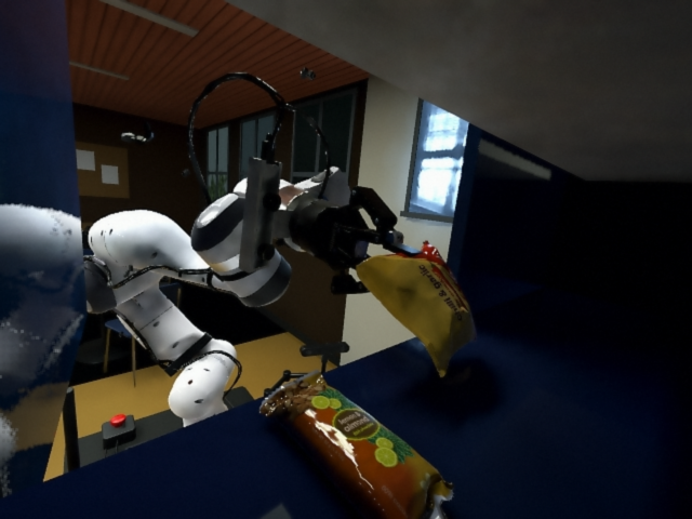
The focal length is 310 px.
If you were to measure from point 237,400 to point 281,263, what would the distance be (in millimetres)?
1045

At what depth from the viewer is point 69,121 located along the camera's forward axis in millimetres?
420

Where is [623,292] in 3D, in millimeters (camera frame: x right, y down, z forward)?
(539, 64, 598)

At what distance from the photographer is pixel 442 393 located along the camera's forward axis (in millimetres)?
261

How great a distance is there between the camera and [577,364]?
33.5 cm

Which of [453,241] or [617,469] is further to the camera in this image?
[453,241]

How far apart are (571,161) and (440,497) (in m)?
0.479

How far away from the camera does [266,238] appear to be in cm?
37.4

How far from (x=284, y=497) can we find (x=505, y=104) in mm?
297

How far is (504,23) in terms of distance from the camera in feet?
0.445

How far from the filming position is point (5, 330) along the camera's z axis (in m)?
0.173

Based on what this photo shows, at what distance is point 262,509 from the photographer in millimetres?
152

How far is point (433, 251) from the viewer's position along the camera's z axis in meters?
0.319

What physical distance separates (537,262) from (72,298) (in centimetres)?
78.0

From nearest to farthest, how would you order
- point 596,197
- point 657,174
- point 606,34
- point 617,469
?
point 606,34 → point 617,469 → point 657,174 → point 596,197

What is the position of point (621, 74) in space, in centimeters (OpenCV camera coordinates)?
(15.3, -10.3, 17.1)

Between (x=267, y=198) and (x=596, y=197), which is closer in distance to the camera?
(x=267, y=198)
